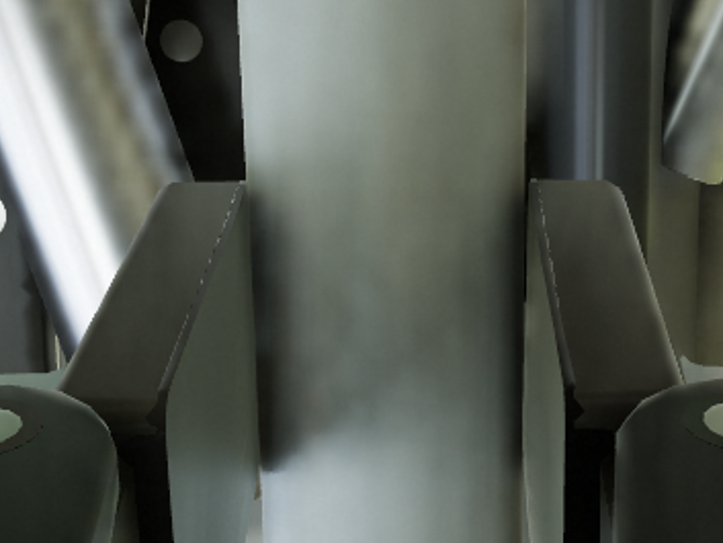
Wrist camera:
(1) How far does the camera sit from the surface at [250, 199]?
1. 2 centimeters 2. 11 centimeters 3. 6 centimeters 4. 3 centimeters
Solution: 2
(2) The surface at [705, 386] or the surface at [328, 33]: which one is nearer the camera?
1. the surface at [705, 386] 2. the surface at [328, 33]
Solution: 1
(3) is the surface at [418, 226] further away than 4.7 centimeters from cam
1. No 2. Yes
Solution: 2
(4) Depth comparison between the surface at [359, 39] and the surface at [549, 154]: which is farther?
1. the surface at [359, 39] 2. the surface at [549, 154]
Solution: 2
(5) How far does the camera sit from the surface at [455, 17]?
1. 19 centimeters 2. 11 centimeters
Solution: 2
